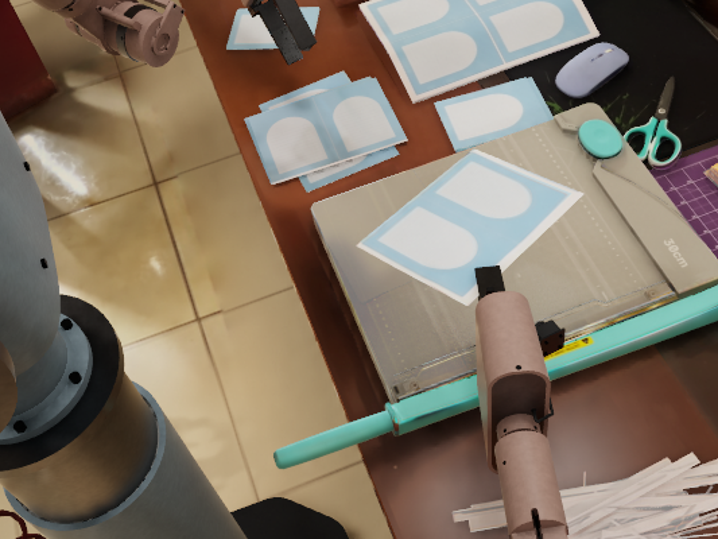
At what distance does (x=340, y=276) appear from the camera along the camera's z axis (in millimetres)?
1065

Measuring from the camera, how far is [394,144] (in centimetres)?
122.8

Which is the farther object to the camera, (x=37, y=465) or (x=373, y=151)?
(x=373, y=151)

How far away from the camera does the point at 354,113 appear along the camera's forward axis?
50.08 inches

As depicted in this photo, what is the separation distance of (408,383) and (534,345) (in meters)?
0.24

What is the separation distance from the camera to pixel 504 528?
35.62 inches

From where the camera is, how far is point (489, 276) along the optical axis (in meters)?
0.90

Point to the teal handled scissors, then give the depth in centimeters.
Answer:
(644, 130), 117.8 centimeters

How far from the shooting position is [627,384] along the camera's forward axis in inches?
38.60

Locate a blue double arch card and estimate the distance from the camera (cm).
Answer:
[361, 120], 126.2 cm

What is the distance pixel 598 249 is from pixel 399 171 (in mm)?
300

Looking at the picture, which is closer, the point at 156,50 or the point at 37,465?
the point at 37,465

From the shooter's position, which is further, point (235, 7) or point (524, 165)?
point (235, 7)

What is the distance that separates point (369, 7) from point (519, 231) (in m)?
0.57

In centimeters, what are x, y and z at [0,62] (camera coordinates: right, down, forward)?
(-94.6, -54.6, 238.3)

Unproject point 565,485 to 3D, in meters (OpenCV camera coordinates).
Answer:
(0.215, 0.225, 0.923)

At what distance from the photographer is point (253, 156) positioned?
4.113 ft

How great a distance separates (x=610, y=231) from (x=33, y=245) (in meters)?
0.68

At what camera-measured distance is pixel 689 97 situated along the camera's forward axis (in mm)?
1216
